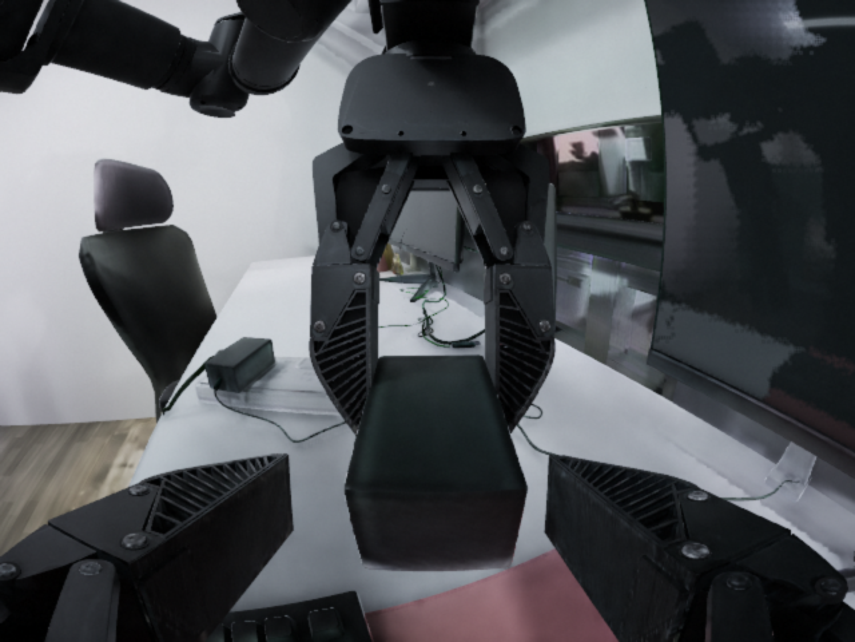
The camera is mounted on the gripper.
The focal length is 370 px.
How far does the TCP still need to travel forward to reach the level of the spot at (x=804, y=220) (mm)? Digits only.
7
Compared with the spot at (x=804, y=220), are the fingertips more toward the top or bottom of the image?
bottom
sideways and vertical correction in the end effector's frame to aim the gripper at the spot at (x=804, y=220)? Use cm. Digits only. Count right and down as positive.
(+21.6, -11.3)
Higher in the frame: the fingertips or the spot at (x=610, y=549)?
the fingertips
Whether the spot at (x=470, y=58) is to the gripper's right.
yes
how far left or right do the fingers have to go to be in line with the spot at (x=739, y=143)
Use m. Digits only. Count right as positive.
+0.196
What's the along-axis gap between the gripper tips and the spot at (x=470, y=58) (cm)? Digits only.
0.7
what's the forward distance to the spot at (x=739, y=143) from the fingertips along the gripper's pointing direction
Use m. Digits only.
0.032
